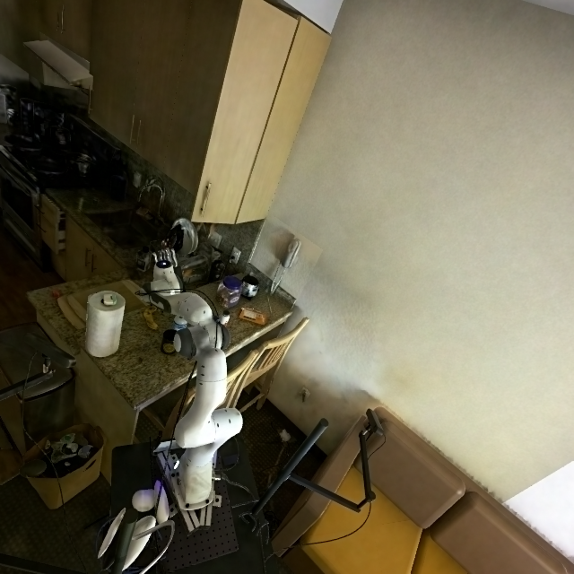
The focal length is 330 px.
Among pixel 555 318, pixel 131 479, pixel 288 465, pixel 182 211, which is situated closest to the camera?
pixel 288 465

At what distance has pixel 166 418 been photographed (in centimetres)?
174.4

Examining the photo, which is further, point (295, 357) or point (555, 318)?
point (295, 357)

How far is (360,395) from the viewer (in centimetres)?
218.3

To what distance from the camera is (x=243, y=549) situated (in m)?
1.312

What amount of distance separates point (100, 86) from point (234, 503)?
273.7 centimetres

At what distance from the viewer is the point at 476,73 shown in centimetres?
139.2

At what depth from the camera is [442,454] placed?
6.457 feet

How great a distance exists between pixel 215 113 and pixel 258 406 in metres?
2.147

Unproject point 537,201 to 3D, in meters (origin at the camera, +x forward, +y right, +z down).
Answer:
(1.395, 1.062, -0.363)

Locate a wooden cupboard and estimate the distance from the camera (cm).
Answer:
[268,34], 141.8 cm

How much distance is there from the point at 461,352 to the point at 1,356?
2351 mm

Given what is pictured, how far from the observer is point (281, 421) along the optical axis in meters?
2.700

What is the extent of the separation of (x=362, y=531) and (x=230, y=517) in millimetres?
866

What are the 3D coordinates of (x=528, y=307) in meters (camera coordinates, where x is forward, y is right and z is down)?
(1.518, 1.114, 0.093)

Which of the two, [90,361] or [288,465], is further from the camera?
[90,361]

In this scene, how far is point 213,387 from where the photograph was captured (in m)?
1.173

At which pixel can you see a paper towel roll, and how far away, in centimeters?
[100,315], 135.3 centimeters

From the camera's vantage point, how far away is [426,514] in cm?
187.2

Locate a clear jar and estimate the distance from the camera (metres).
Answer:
[223,292], 2.019 metres
